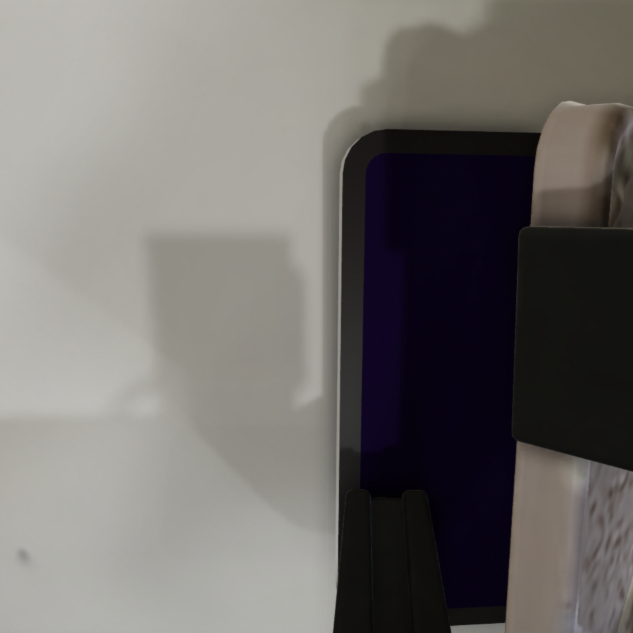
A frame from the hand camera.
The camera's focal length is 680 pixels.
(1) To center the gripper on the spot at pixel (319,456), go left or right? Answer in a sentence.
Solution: Relative to my fingers, the spot at pixel (319,456) is on my left.
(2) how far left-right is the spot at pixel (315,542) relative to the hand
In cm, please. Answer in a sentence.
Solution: Lining my fingers up with the spot at pixel (315,542) takes a sideways move of 1.4 centimeters to the left.
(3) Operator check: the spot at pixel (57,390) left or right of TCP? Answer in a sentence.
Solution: The side of the gripper that the spot at pixel (57,390) is on is the left.
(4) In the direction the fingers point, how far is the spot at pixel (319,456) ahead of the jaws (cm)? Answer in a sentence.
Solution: Depth-wise, along the approach, the spot at pixel (319,456) lies in front of the fingers by 2.1 centimeters.
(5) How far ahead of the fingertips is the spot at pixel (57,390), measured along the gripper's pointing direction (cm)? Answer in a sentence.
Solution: The approach depth from the fingertips to the spot at pixel (57,390) is about 2.8 centimeters.
